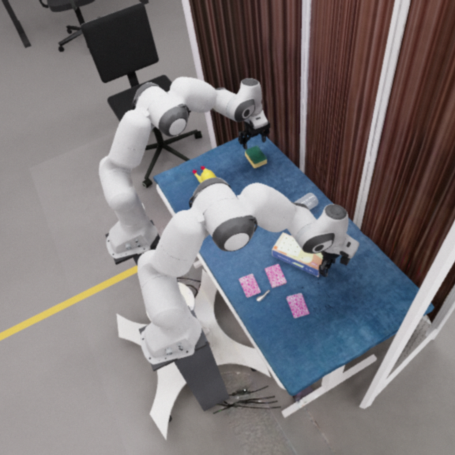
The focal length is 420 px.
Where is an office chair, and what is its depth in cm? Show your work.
Location: (122, 103)
Opposite edges: (98, 73), (157, 52)
Apparent size = sqrt((157 - 98)^2 + (73 - 52)^2) = 63 px
True size ≈ 41.5 cm
Distance = focal length * true size / apparent size = 420 * 41.5 / 63 = 276.7 cm
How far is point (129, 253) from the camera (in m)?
1.767
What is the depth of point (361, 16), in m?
1.368
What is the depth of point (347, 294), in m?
1.548
